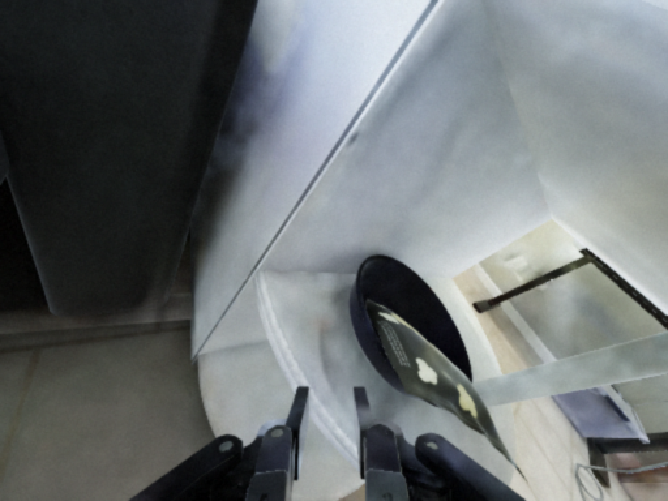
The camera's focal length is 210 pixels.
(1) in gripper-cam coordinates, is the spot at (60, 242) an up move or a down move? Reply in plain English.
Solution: For pointing at the spot at (60, 242), the required shift in the wrist image is up.
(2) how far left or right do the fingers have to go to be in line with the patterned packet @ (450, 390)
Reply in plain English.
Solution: Laterally, the patterned packet @ (450, 390) lies away from the gripper tips by 85 mm right.
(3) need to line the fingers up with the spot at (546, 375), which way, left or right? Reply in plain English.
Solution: From the hand's current position, the spot at (546, 375) is to the right.
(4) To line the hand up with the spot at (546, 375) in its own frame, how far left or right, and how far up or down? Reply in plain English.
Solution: The in-plane displacement from the gripper axis to the spot at (546, 375) amounts to 245 mm right and 38 mm down.
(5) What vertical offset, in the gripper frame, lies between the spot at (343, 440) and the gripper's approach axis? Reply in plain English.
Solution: According to the wrist camera, the spot at (343, 440) sits relative to the claw's center line at 61 mm down.
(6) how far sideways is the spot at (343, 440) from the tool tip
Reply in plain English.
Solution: The left-right offset of the spot at (343, 440) with respect to the end effector is 10 mm right.
